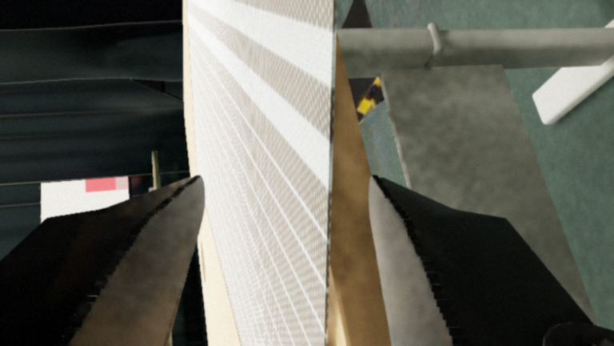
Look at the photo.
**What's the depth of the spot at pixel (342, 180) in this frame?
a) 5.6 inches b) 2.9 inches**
a)

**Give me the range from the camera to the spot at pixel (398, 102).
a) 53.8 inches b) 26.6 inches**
b)

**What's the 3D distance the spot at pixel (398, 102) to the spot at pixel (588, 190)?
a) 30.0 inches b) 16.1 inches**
b)

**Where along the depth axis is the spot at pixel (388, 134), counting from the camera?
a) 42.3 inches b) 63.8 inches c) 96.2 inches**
b)

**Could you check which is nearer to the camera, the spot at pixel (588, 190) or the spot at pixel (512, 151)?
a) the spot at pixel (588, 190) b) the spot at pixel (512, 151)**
b)

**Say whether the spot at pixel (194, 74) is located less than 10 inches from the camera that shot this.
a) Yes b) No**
b)

